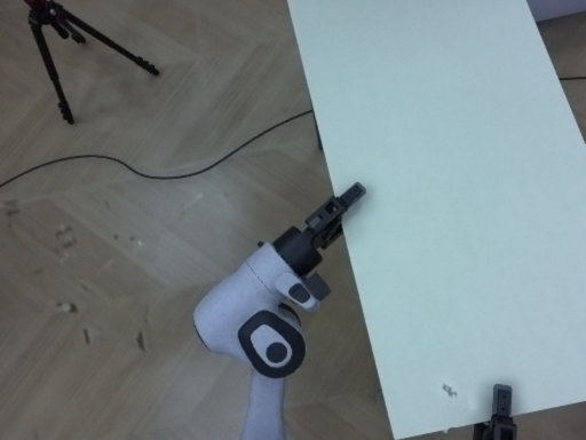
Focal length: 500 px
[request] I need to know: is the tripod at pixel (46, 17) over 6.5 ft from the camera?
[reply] Nope
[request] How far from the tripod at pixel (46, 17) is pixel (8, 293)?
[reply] ~2.9 ft
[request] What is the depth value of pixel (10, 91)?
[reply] ~6.1 ft
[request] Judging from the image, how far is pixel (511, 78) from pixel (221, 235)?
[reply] ~3.3 ft
